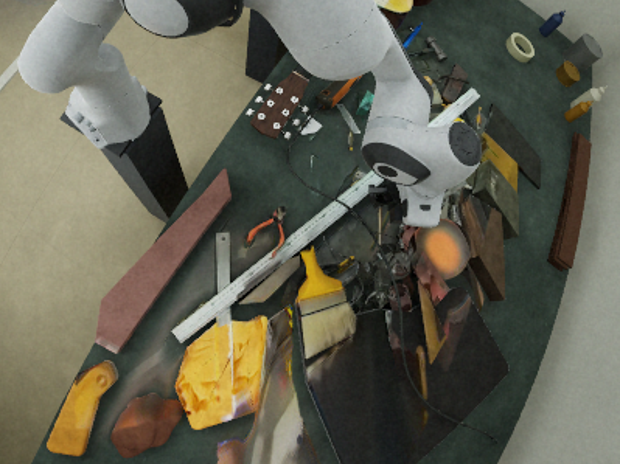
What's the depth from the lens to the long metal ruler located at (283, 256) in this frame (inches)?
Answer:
Around 31.5 inches.
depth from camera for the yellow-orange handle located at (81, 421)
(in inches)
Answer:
Around 25.0 inches.
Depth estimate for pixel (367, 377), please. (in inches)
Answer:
Around 29.7 inches.
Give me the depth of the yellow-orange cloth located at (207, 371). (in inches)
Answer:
Around 28.5 inches.
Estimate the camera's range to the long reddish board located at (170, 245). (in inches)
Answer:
Around 29.6 inches.
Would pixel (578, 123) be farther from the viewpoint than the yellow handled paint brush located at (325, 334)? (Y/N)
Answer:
Y.
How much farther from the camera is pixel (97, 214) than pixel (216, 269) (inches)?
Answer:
Around 28.9 inches.
